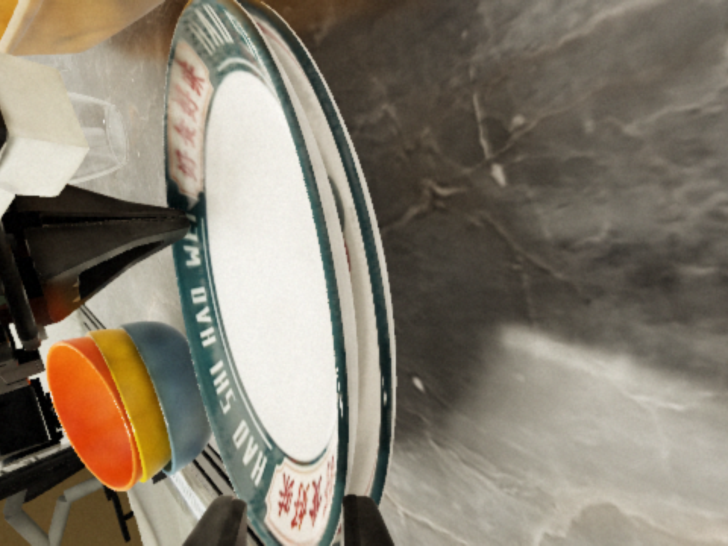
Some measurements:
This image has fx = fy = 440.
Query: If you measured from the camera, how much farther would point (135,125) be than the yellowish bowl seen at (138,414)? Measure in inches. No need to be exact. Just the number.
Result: 2
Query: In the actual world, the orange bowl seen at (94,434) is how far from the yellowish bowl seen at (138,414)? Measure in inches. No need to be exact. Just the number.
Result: 4
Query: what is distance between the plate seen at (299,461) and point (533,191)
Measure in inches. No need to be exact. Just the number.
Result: 5
